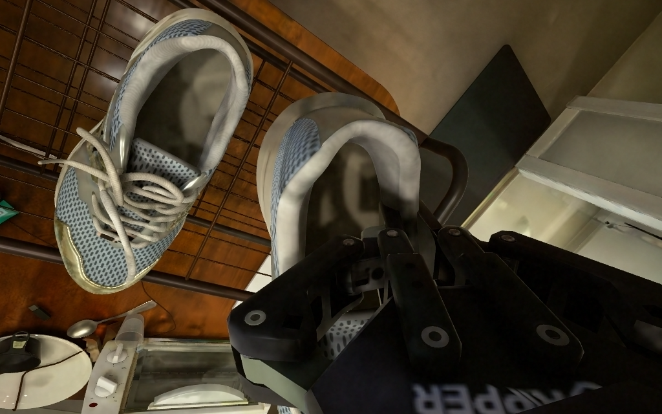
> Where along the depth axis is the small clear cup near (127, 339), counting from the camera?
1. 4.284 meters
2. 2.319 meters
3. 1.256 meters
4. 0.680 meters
4.
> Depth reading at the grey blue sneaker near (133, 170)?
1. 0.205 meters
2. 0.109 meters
1.
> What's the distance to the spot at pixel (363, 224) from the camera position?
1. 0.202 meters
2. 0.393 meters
1.
